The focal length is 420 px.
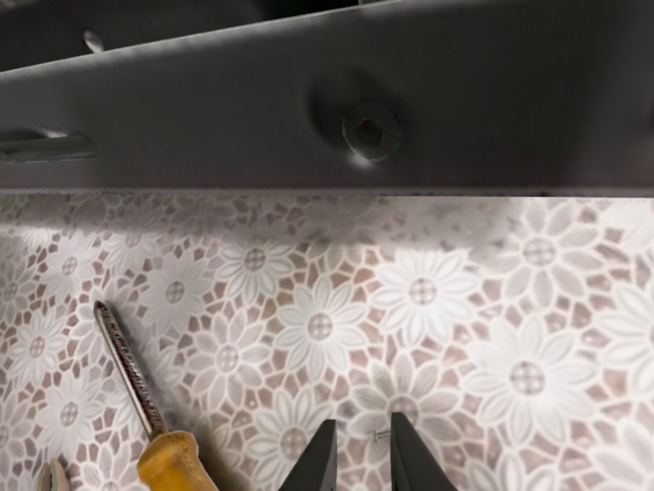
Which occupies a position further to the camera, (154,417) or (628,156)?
(154,417)

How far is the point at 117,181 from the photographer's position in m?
0.052

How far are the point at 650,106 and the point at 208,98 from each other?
1.34 inches

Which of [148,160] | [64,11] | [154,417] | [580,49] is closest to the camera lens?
[580,49]

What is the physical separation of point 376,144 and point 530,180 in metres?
0.012

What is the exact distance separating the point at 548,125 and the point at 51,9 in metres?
0.095

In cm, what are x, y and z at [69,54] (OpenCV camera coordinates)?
(-5.2, -3.9, 9.0)

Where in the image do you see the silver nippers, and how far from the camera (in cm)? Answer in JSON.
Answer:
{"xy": [57, 476], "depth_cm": 16.8}

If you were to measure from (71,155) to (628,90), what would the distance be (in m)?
0.056

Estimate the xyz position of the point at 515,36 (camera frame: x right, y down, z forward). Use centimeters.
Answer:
(1.2, -1.3, 2.6)

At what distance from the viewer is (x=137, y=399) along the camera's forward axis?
0.510 feet

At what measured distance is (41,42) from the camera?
0.090m

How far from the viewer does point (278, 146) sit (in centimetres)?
3.8

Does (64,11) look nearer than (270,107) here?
No

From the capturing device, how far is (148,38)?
0.080 metres

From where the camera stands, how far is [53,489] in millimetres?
165

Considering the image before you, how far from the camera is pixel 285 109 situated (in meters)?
0.036

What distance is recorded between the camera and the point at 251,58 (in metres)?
0.034

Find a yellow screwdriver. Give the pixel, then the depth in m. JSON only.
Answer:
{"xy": [180, 472], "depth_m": 0.135}
